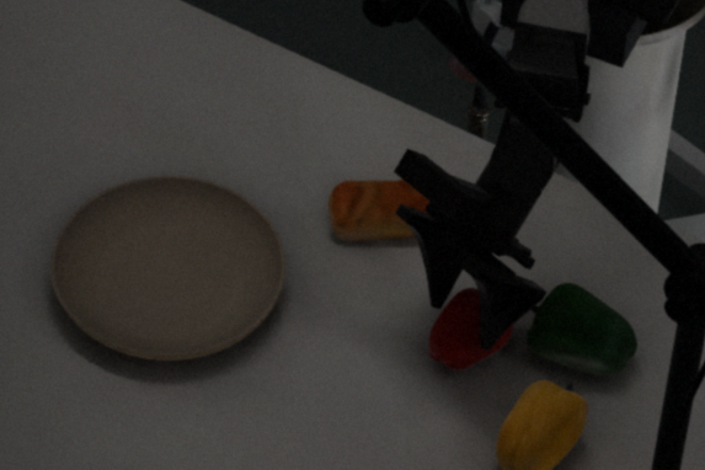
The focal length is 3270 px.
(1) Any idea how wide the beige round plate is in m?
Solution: 0.22
